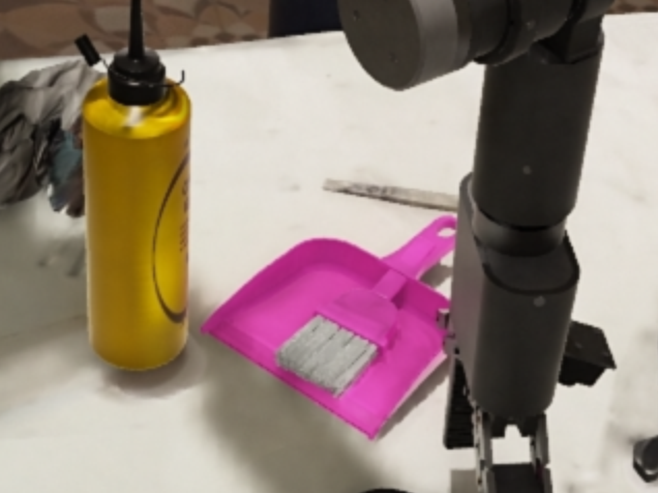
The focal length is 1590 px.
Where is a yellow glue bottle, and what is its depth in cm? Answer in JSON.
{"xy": [125, 293], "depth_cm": 92.3}
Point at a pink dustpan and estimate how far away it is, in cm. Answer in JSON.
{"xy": [265, 295], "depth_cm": 101.5}
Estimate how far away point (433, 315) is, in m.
1.001
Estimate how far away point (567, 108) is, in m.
0.663
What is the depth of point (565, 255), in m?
0.716
